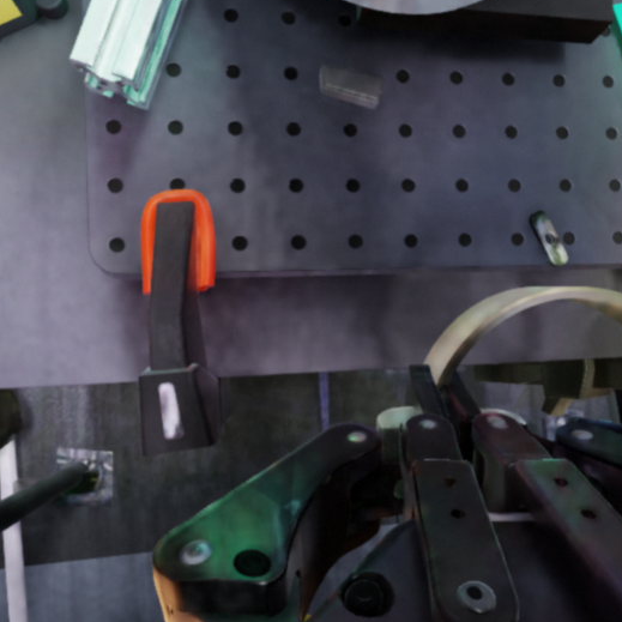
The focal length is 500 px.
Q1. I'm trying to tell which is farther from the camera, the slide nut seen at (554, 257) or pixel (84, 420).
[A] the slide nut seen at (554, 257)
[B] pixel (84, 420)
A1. B

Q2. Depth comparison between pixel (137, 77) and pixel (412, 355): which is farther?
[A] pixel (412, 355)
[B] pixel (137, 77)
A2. A

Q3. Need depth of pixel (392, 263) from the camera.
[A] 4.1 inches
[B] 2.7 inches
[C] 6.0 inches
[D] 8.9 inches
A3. D

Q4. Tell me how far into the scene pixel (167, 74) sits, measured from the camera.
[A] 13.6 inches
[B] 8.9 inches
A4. B

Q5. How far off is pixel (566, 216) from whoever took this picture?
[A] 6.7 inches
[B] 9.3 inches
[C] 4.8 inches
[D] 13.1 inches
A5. B

